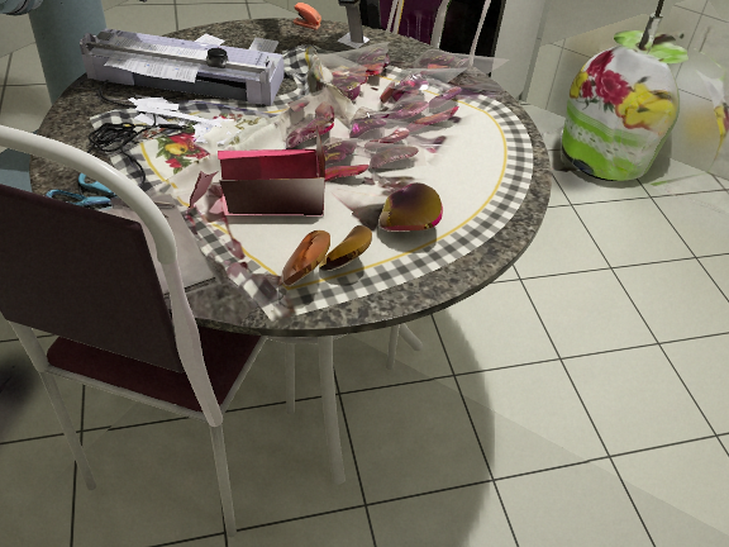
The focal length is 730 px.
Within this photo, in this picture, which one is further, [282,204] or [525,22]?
[525,22]

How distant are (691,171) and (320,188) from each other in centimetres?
208.6

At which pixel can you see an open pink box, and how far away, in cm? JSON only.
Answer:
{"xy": [244, 191], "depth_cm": 124.9}

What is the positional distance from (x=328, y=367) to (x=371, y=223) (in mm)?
488

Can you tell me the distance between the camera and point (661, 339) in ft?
7.16

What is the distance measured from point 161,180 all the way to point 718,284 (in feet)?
6.12

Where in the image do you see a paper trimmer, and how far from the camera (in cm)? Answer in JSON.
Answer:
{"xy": [241, 76], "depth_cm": 149.2}

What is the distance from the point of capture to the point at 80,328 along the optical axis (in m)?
1.20

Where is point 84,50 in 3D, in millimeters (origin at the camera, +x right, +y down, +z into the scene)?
(-562, -449, 1507)

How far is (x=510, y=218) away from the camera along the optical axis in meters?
1.33

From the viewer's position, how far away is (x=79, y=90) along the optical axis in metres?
1.53

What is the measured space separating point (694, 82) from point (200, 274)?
2199 mm

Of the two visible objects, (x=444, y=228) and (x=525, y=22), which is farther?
(x=525, y=22)

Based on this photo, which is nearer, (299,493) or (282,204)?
(282,204)

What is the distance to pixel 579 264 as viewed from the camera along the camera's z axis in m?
2.40

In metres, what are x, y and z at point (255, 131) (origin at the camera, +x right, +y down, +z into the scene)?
(-0.213, -0.278, 1.445)

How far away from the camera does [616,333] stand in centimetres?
218.9

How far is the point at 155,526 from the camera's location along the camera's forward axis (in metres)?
1.70

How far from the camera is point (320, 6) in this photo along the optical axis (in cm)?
339.3
